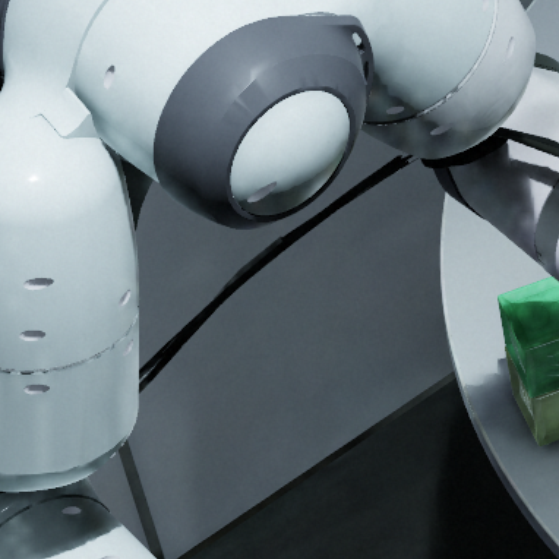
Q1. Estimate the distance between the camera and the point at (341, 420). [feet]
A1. 11.2

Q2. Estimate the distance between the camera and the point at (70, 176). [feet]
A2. 5.6

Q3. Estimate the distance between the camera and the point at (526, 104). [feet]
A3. 6.7

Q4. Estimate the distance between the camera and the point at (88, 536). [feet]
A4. 6.1

